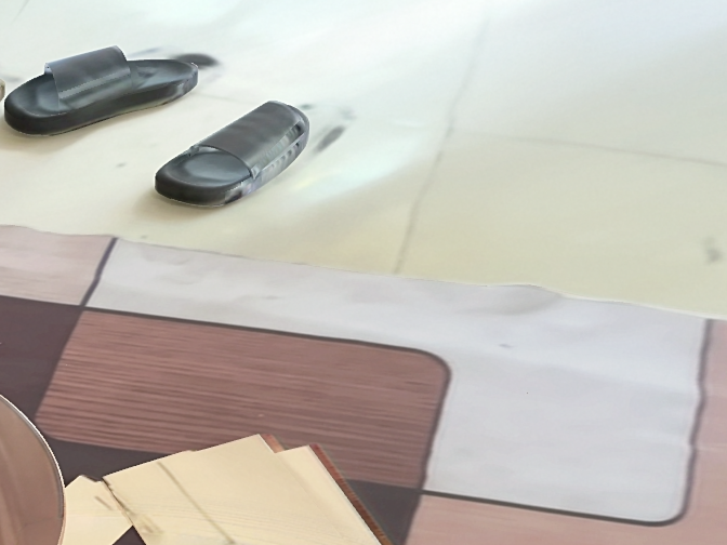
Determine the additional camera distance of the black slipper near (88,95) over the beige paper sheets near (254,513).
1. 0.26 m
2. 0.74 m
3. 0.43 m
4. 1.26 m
2. 0.74 m
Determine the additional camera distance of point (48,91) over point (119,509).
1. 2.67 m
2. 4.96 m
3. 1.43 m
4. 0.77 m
4. 0.77 m
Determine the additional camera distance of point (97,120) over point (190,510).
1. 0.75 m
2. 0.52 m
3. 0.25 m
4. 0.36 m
1. 0.75 m
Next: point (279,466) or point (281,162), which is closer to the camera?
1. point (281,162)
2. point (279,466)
2. point (279,466)
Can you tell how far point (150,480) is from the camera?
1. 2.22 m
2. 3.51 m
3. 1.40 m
2. 3.51 m
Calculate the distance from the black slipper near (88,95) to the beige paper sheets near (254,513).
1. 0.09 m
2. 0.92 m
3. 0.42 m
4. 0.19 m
2. 0.92 m
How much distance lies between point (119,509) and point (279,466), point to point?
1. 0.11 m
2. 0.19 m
2. 0.19 m
